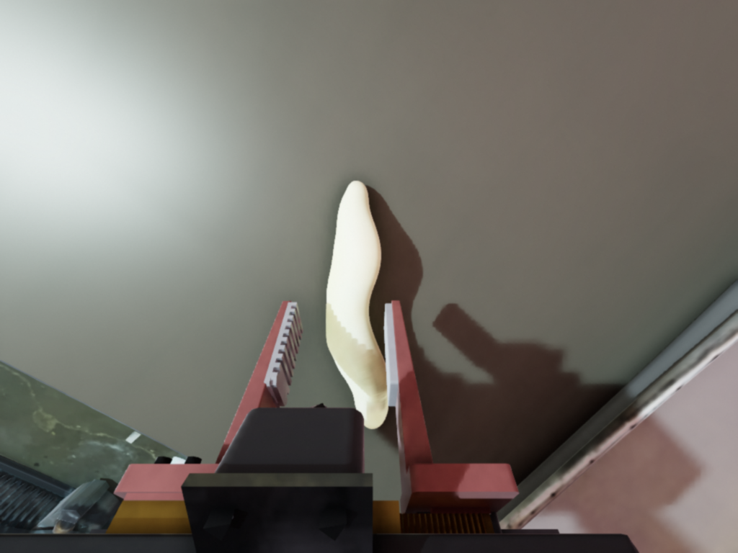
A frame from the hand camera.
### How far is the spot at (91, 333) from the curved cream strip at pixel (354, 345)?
15.7 cm

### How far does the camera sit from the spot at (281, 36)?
14.9 cm

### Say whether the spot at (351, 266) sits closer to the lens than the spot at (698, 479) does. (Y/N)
Y

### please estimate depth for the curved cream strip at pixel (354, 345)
14.7 cm

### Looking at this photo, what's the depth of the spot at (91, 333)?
16.8 cm

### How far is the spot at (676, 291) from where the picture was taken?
19.5 cm

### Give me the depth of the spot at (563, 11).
15.7 cm

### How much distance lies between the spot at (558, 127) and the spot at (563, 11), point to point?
5.9 cm

